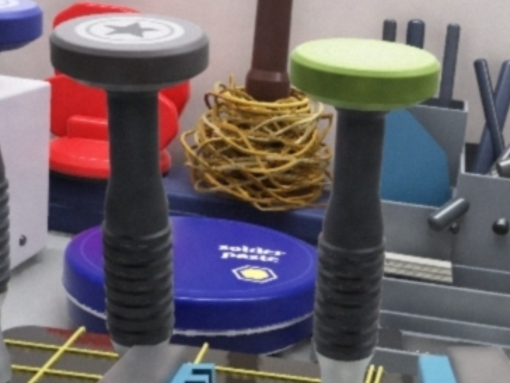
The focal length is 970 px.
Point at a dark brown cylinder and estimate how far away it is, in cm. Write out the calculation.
Position in the image: (268, 55)
Edge pixels: (253, 34), (290, 38)
Apparent size = sqrt((290 - 253)^2 + (38 - 34)^2) = 37 px
Physical size ≈ 1.6 cm
Distance from the camera = focal length * physical size / apparent size = 970 * 1.6 / 37 = 41.9 cm
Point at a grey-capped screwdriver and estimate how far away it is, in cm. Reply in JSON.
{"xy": [136, 202], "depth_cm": 12.8}
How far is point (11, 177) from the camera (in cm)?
35.8
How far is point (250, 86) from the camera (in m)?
0.419
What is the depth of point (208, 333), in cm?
31.2
